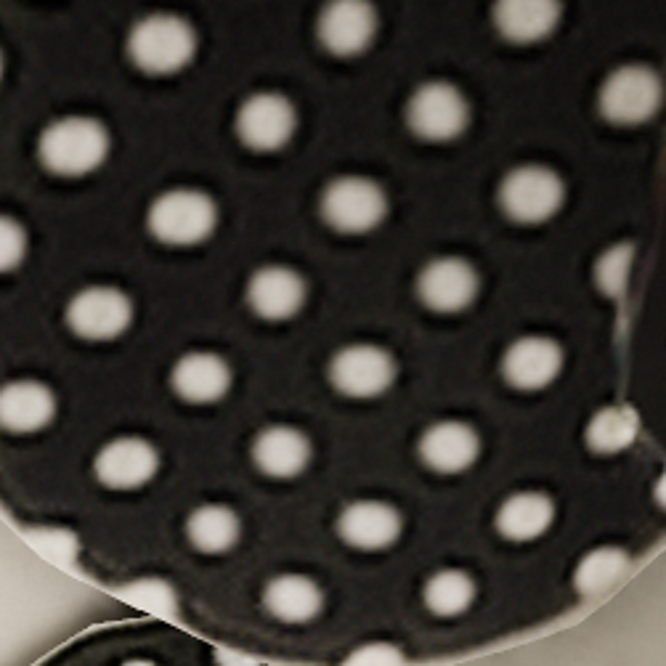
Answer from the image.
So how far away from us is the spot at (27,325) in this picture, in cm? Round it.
Around 9 centimeters.
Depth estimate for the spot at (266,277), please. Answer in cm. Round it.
Around 9 centimeters.
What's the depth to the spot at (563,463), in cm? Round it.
Around 9 centimeters.
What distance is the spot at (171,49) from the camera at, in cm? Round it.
Around 9 centimeters.
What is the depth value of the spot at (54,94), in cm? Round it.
Around 8 centimeters.
